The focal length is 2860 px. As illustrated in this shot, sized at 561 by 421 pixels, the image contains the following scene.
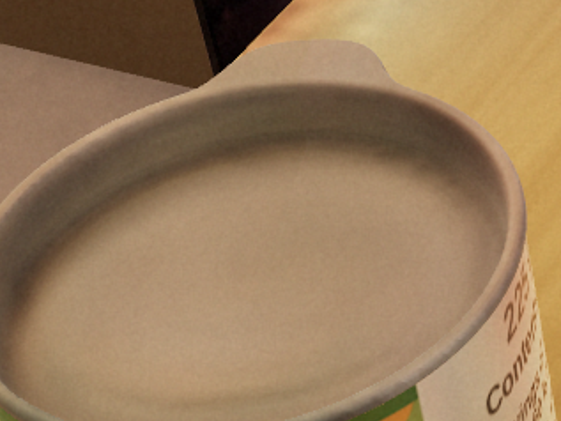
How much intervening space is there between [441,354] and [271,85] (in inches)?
2.20

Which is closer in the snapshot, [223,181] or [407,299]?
[407,299]

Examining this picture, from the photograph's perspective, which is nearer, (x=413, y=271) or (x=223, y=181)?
(x=413, y=271)

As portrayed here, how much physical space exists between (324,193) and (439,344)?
4.3 centimetres

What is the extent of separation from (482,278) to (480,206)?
0.041 feet

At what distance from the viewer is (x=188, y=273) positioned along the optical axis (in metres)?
0.323

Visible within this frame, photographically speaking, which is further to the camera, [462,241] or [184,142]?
[184,142]

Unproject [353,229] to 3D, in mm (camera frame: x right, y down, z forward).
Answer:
(8, 2, 324)

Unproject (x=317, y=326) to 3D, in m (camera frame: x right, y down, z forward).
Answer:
(0.004, 0.013, 0.311)

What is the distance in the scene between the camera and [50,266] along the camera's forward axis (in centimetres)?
33.0

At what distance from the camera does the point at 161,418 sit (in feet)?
0.999

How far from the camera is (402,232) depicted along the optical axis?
12.65 inches

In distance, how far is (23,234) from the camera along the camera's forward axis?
0.328 m

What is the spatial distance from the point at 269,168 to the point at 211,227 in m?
0.012

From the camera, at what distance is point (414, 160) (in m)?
0.331

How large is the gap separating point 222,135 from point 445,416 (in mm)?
58

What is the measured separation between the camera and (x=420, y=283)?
313 mm

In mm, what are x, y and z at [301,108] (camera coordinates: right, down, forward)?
(2, -12, 336)

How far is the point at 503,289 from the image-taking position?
0.976 ft

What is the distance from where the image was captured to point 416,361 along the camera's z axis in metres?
0.290
